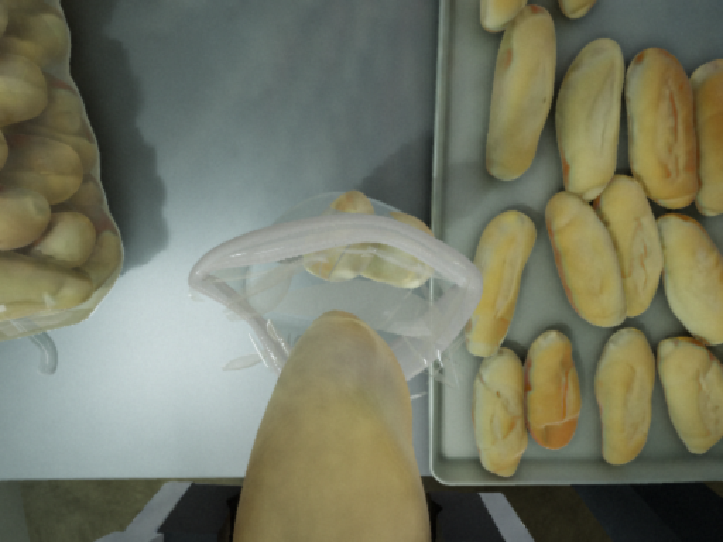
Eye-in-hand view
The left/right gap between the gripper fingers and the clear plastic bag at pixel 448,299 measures 6.2 cm right.
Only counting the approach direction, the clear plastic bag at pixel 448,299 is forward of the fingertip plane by 16.7 cm.
